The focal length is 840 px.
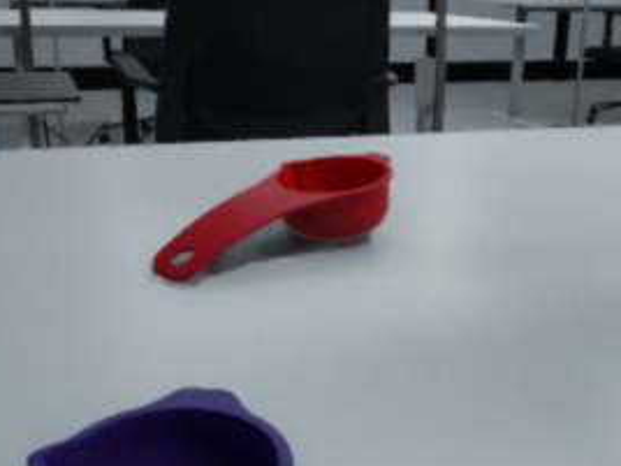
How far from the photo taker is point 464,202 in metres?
0.487

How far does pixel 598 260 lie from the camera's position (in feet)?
1.279

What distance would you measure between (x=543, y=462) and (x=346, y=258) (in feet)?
0.579

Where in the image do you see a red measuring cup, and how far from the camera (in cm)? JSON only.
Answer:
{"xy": [325, 214], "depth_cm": 39.4}

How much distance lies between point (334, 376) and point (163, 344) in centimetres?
6.4

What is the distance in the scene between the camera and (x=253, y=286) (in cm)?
35.4

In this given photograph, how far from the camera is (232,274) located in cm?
36.7

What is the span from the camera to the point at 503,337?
306mm

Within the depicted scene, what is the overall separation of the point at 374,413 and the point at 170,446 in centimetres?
6.7

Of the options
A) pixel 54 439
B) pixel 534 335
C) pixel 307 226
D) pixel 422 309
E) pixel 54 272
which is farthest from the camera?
pixel 307 226

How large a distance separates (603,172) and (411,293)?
10.94 inches

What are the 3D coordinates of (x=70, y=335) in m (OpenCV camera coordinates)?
(-0.086, 0.037, 0.306)

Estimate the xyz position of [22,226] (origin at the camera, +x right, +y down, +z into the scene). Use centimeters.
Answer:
(-14.6, -0.3, 43.4)

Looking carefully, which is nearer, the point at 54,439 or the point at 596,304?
the point at 54,439

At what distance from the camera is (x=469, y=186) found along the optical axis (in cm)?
52.5

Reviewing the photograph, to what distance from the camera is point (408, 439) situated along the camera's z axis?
239 mm

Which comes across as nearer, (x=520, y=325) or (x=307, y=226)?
(x=520, y=325)

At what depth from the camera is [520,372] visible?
0.916 feet
